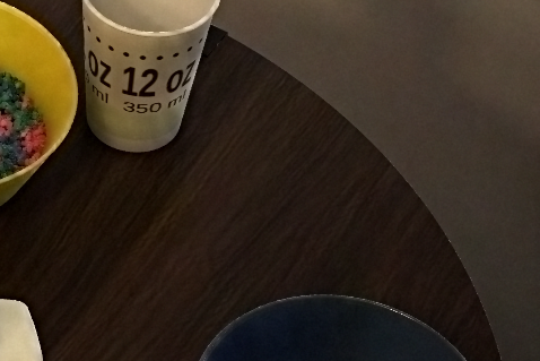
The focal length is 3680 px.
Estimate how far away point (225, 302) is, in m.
2.280
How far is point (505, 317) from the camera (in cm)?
299.9
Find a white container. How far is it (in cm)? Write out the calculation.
Location: (144, 60)
Opposite edges: (83, 43), (204, 43)
Span in the image = 204 - 83 = 121 px
True span ≈ 7.7 cm
Depth = focal length · true span / span in the image = 3680 · 7.7 / 121 = 234.2 cm
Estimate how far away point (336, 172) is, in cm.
236.1
